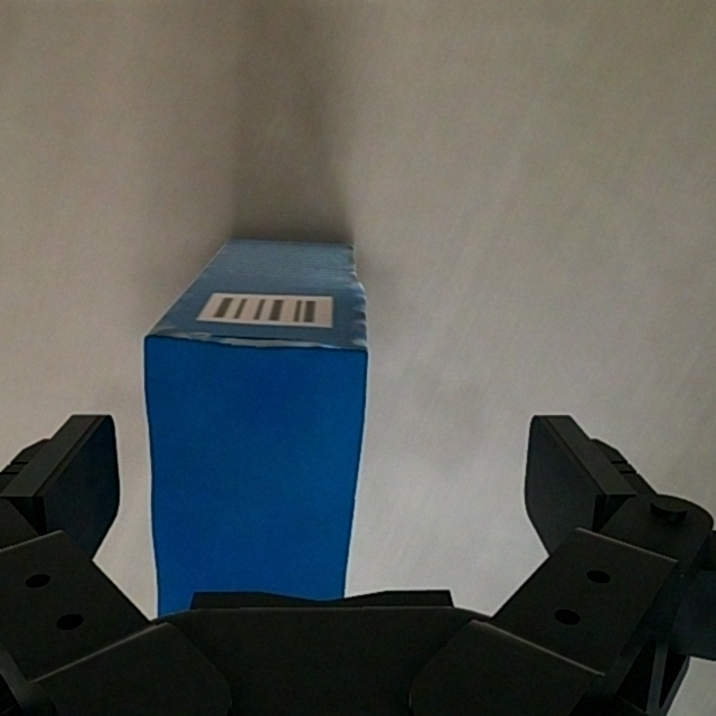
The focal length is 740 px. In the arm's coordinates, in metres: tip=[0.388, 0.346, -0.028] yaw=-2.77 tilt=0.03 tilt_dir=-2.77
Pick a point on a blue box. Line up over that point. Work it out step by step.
Blue box: pixel (262, 397)
Where the gripper would land: (323, 425)
Offset right in the picture ≈ -0.013 m
Offset up in the picture ≈ 0.007 m
Picture right, in the arm's axes = (cos(yaw), sin(yaw)) = (cos(-2.77), sin(-2.77)) = (-0.932, -0.363)
Picture up, in the arm's axes = (-sin(yaw), cos(yaw)) = (0.363, -0.932)
Move = offset right × picture right + offset up × picture up = -0.013 × (-0.932, -0.363) + 0.007 × (0.363, -0.932) = (0.015, -0.002) m
New position = tip + move = (0.388, 0.346) + (0.015, -0.002) = (0.403, 0.344) m
Distance to move = √(0.015² + (-0.002)²) = 0.015 m
Lined up already (within 0.02 m)? 0.015 < 0.02, so yes
